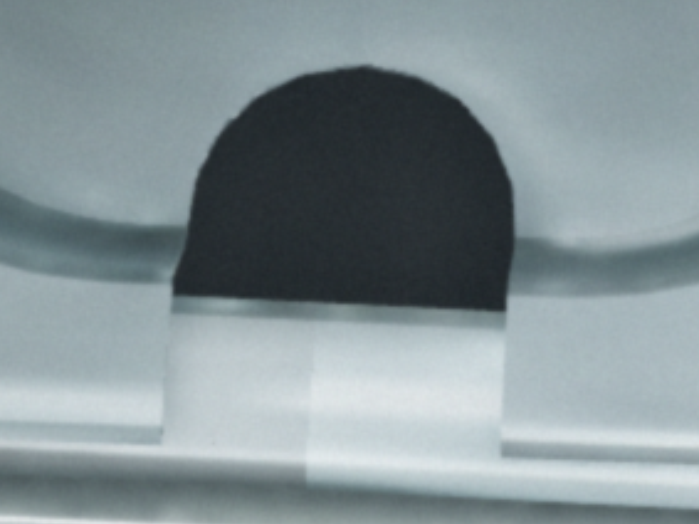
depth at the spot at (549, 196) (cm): 32.0
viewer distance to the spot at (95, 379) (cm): 31.2
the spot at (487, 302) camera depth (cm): 37.7
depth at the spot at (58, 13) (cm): 32.6
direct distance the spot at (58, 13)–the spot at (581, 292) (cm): 4.2
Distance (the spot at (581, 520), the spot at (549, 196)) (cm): 2.3
